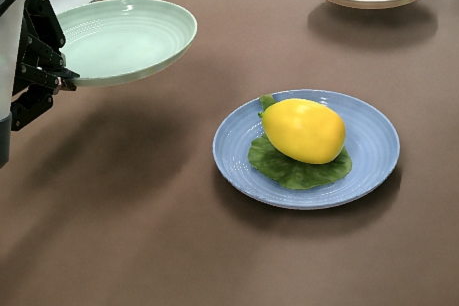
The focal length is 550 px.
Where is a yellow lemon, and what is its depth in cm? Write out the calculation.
Position in the image: (298, 126)
Opposite edges: (265, 110), (341, 148)
Size in pixels = sqrt((341 - 265)^2 + (148 - 110)^2) = 85 px
True size ≈ 8.9 cm
Depth = focal length * true size / size in pixels = 550 * 8.9 / 85 = 57.6 cm
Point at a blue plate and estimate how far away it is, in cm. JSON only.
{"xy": [369, 143], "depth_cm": 61.0}
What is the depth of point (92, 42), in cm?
66.5
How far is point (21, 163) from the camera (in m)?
0.632
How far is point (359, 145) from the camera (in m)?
0.612
